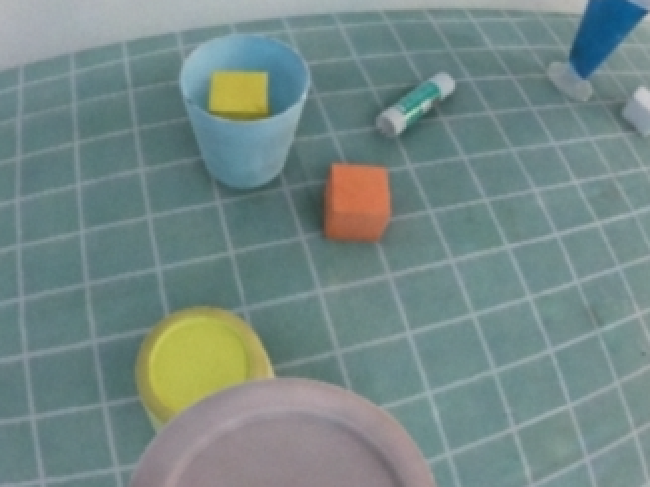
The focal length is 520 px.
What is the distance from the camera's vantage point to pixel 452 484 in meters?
0.273

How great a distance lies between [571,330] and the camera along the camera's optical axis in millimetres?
329

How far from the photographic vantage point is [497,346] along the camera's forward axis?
1.039ft

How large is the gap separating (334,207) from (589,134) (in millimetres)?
274

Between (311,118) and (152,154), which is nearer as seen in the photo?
(152,154)

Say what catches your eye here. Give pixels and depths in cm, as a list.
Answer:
- white block (641, 110): 41.8 cm
- orange block (362, 191): 31.3 cm
- light blue cup (249, 158): 30.1 cm

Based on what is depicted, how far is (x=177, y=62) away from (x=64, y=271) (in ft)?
0.643

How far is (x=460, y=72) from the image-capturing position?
0.428 meters

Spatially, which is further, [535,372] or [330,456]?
[535,372]

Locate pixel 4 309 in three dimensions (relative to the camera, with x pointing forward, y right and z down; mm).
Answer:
(282, -204, 41)

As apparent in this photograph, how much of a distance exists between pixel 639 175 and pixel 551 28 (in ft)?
0.616

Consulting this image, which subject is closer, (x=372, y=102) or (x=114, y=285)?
(x=114, y=285)

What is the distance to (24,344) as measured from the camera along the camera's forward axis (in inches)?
10.80

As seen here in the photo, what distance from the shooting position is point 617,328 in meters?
0.335

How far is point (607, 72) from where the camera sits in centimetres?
47.1

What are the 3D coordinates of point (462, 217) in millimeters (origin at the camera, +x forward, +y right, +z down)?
(357, 97, -19)

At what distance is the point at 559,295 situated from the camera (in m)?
0.341

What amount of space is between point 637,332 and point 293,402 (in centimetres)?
35.0
